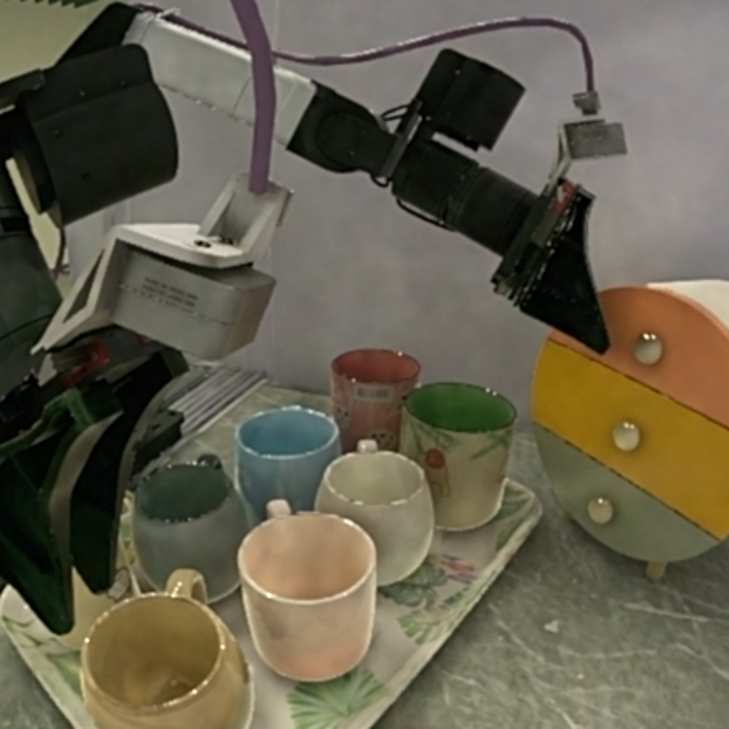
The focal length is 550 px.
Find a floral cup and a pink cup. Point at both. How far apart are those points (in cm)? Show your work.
Floral cup: at (441, 423), depth ≈ 55.4 cm
Pink cup: at (330, 560), depth ≈ 39.3 cm
Gap in the image plane ≈ 14.0 cm
Depth gap = 55.4 - 39.3 = 16.1 cm
Straight-line distance = √(gap in the image plane² + depth gap²) = √(14.0² + 16.1²) = 21.3 cm
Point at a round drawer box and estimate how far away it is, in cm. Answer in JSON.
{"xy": [640, 420], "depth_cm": 41.9}
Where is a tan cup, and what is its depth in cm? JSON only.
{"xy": [144, 645], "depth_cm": 31.9}
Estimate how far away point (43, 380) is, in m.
0.15
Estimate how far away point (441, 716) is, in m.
0.34
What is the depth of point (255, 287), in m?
0.16
